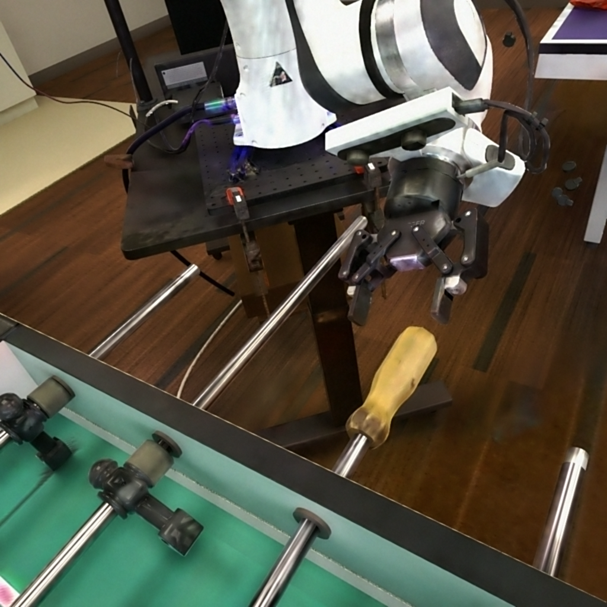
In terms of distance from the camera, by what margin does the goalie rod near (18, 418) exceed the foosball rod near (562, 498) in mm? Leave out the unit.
122

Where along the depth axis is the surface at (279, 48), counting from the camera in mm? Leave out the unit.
786

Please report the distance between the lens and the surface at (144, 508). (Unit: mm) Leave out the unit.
408

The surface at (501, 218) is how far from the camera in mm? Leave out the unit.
2023

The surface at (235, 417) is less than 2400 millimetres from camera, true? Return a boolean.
true

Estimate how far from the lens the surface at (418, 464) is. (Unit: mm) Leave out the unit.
1296

